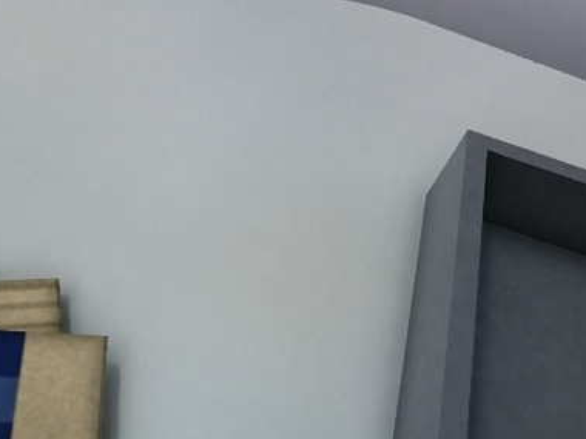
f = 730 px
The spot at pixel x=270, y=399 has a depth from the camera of 23.3 cm.
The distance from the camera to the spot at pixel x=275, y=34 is 34.9 cm.
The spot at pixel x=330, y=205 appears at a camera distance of 29.2 cm.
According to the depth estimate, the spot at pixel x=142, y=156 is 28.2 cm from the camera.
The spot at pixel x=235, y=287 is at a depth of 25.6 cm.
